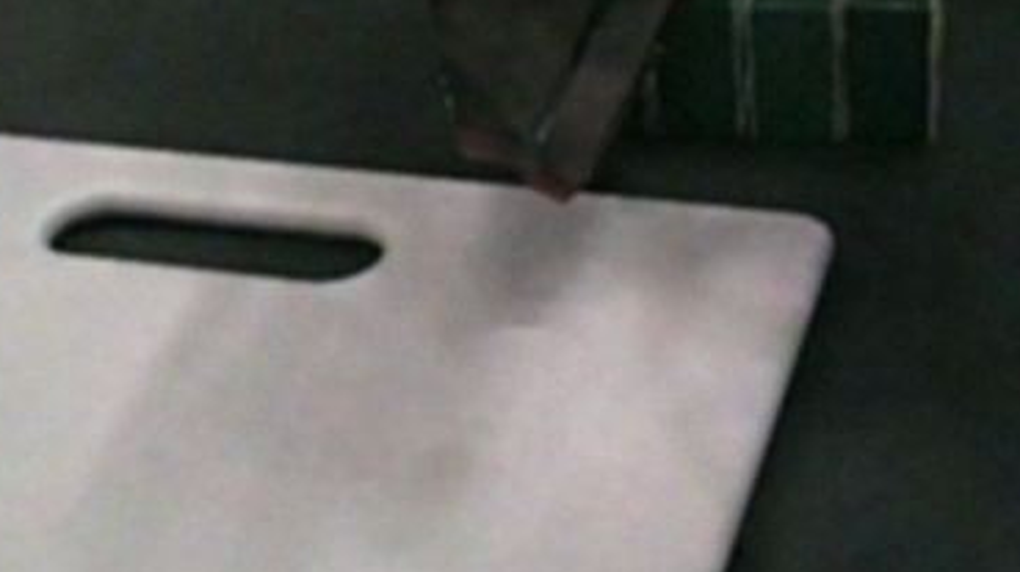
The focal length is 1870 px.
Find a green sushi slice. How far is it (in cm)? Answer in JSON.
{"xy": [797, 17], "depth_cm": 43.0}
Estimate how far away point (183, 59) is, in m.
0.507
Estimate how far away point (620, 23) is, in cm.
38.2
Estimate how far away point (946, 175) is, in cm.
43.4
